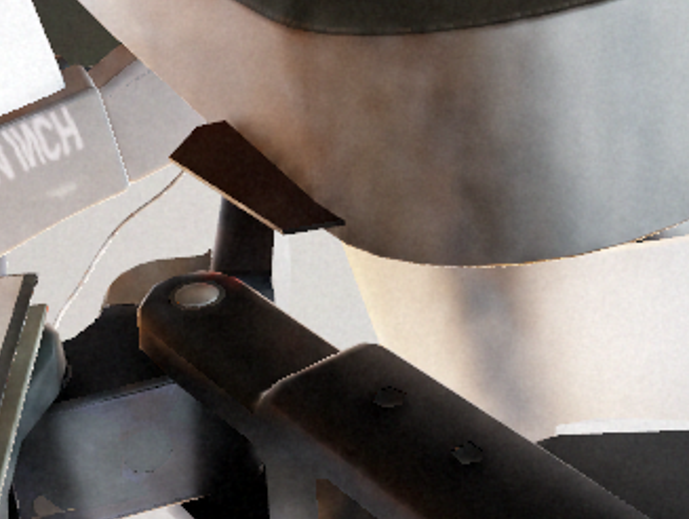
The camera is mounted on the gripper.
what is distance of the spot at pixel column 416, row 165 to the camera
around 7.7 centimetres
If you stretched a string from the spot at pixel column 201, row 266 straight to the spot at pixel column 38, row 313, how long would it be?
around 2.4 centimetres
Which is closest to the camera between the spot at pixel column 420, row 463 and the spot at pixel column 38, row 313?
the spot at pixel column 420, row 463
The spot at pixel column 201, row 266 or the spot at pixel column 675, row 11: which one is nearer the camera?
the spot at pixel column 675, row 11
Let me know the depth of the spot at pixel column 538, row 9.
around 7.0 centimetres
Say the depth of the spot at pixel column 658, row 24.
around 7.1 centimetres
